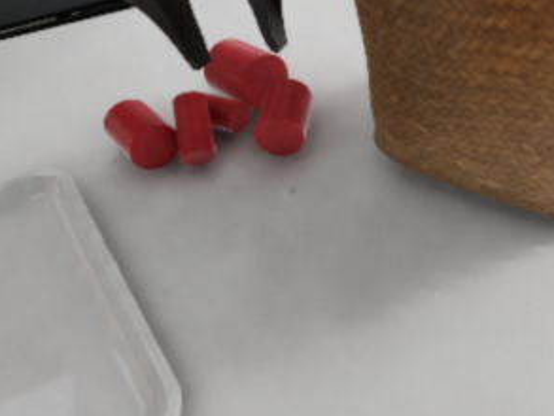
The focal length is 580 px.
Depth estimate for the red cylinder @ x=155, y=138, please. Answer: Roughly 437 millimeters from the viewpoint.
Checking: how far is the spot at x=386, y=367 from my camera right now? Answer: Depth: 294 millimeters.
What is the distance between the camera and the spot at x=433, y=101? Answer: The camera is 292 millimeters from the spot at x=433, y=101.
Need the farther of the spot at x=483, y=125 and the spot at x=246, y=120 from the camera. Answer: The spot at x=246, y=120 is further.
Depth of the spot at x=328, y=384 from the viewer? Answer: Its depth is about 298 millimeters.
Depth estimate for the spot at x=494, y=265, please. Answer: 314 millimeters from the camera.
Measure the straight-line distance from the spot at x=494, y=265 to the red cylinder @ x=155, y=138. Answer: Somewhere around 252 millimeters.
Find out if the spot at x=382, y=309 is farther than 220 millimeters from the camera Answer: Yes
